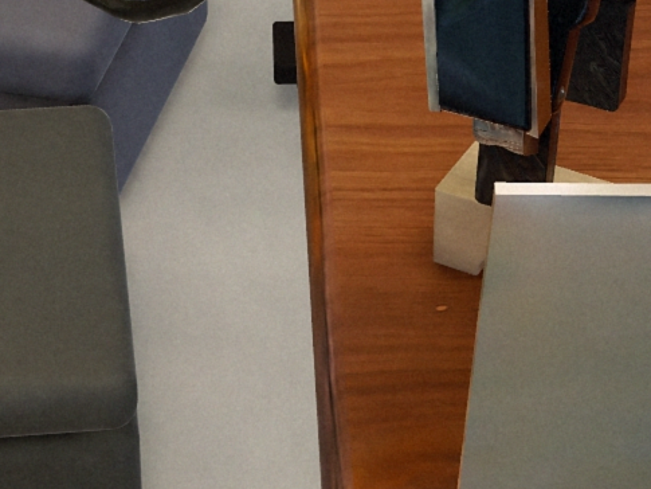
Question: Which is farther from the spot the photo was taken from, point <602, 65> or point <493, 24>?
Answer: Point <602, 65>, it's more distant.

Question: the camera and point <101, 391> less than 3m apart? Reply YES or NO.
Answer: YES

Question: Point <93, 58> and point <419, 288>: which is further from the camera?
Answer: Point <93, 58> sits farther back.

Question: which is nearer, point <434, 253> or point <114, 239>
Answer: Point <434, 253> is closest.

